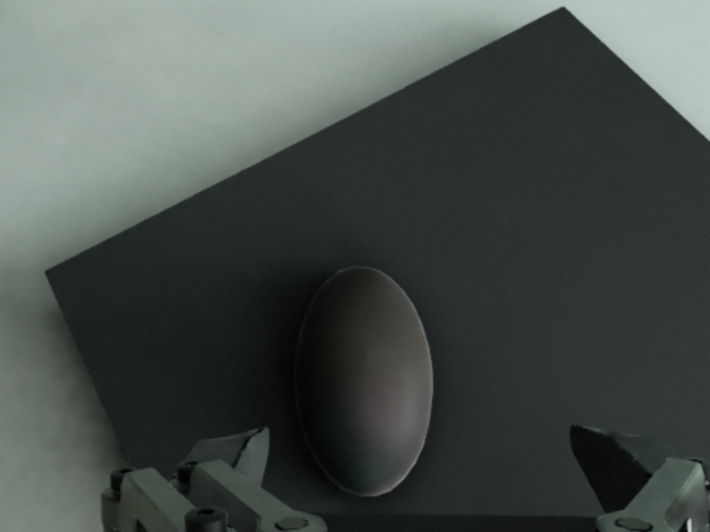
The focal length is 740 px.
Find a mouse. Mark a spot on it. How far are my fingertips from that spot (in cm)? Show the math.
Where the fingertips would meet: pixel (416, 431), depth ~ 22.3 cm
Mouse: pixel (363, 367), depth ~ 29.5 cm
Ahead = object depth - fingertip depth = 29.5 - 22.3 = 7.2 cm
Right of the fingertips ~ -1.1 cm
Down from the fingertips ~ -0.2 cm
Straight-line distance = sqrt(ahead**2 + right**2 + down**2) = sqrt(7.2**2 + (-1.1)**2 + (-0.2)**2) = 7.3 cm
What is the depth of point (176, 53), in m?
0.475
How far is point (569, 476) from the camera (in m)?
0.303
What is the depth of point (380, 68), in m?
0.456
